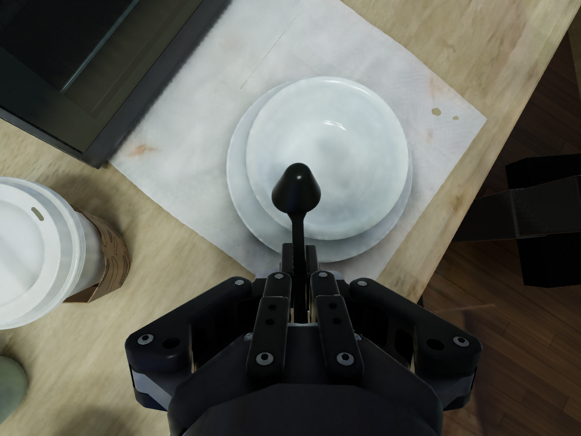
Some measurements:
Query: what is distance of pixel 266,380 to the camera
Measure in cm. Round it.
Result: That's 10 centimetres.
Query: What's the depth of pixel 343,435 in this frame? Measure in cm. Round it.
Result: I'd say 7 centimetres.
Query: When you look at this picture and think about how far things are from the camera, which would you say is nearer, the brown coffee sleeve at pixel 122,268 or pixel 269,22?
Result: The brown coffee sleeve at pixel 122,268, by the look of it.
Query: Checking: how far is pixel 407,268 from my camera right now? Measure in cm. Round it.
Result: 33 centimetres from the camera.
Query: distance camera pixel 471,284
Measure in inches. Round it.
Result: Close to 50 inches.
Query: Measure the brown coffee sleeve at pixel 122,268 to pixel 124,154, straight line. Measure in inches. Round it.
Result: Somewhere around 4 inches.
